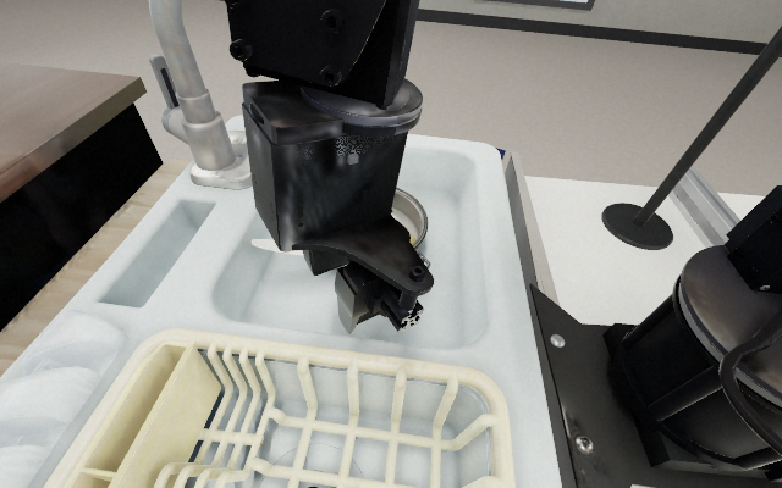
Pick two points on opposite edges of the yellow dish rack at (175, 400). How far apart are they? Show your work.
True size ≈ 18.8 cm
Edges: (96, 408), (507, 408)
Size in the image = 507 - 96 = 411 px
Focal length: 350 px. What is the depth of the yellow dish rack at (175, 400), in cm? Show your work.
Depth = focal length * true size / size in the image = 350 * 18.8 / 411 = 16.0 cm
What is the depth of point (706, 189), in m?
0.411
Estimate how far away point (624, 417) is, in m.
0.228
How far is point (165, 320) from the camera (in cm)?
19.6
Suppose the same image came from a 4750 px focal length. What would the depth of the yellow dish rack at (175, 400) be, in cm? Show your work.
Depth = focal length * true size / size in the image = 4750 * 18.8 / 411 = 217.3 cm
